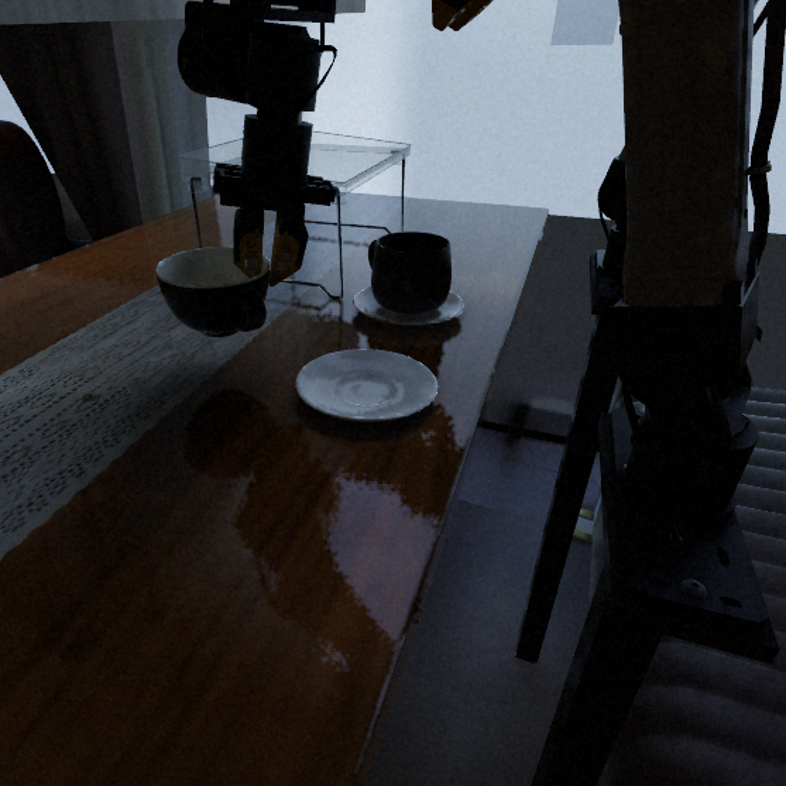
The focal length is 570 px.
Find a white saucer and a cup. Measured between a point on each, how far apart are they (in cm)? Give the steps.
White saucer: at (366, 380), depth ≈ 54.6 cm
Cup: at (208, 305), depth ≈ 49.7 cm
Offset in the image plane ≈ 15.5 cm
Depth offset = 54.6 - 49.7 = 4.9 cm
Distance = sqrt(offset in the image plane^2 + depth offset^2) = sqrt(15.5^2 + 4.9^2) = 16.3 cm
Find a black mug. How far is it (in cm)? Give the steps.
Location: (411, 278)
Opposite edges: (371, 273), (451, 273)
Apparent size = 451 - 371 = 80 px
True size ≈ 9.1 cm
Depth = focal length * true size / apparent size = 570 * 9.1 / 80 = 64.8 cm
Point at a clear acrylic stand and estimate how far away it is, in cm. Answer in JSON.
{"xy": [370, 160], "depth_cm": 80.6}
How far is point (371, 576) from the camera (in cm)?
34.9
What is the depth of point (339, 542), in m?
0.373
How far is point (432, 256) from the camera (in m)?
0.621
